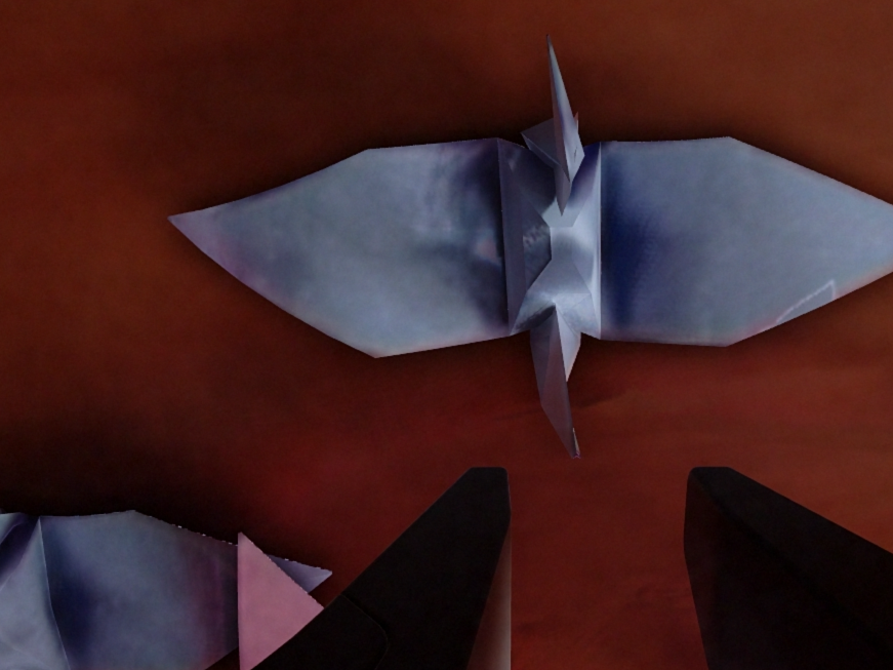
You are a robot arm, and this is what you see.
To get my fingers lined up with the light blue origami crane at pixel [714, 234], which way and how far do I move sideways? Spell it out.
Right: twenty-six millimetres.
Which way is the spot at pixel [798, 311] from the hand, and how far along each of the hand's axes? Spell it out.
Right: forty-one millimetres, up: three millimetres, forward: sixty-two millimetres.
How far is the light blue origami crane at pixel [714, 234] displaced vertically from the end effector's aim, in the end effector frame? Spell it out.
Up: sixteen millimetres.
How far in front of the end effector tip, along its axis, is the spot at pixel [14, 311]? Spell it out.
Eighty-four millimetres.
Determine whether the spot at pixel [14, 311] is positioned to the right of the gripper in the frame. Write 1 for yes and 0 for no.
0
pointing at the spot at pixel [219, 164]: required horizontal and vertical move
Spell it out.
Left: sixty millimetres, up: twenty-three millimetres.
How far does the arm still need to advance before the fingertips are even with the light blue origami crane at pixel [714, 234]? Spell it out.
Sixty-three millimetres.
